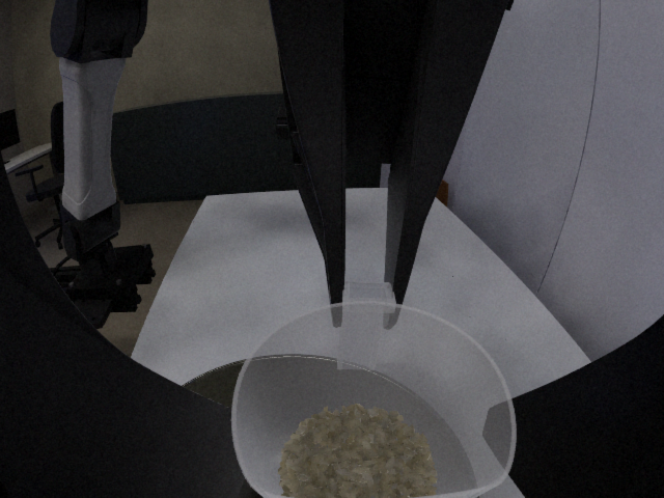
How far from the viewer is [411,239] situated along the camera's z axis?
99 mm

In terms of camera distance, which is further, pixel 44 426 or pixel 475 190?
pixel 475 190

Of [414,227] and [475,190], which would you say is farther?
[475,190]

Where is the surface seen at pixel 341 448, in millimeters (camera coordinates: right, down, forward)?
(4, 73, 102)

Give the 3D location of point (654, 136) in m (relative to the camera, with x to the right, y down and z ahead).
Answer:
(0.398, -0.139, 0.236)

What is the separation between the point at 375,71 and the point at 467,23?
0.136 ft

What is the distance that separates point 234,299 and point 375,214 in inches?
14.39

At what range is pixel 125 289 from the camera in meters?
0.38

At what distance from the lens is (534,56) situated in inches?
16.96

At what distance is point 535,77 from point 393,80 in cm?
54.5

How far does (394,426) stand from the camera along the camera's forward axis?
11.1cm

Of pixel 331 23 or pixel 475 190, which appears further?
pixel 475 190

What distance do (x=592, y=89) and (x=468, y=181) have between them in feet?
1.43

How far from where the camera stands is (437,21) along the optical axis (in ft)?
0.22

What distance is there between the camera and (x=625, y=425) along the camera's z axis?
3.3 cm

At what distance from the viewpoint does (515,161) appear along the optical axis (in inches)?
21.76

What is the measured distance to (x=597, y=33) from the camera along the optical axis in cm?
27.8

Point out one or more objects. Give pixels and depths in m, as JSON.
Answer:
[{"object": "translucent container", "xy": [390, 429], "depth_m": 0.108}]
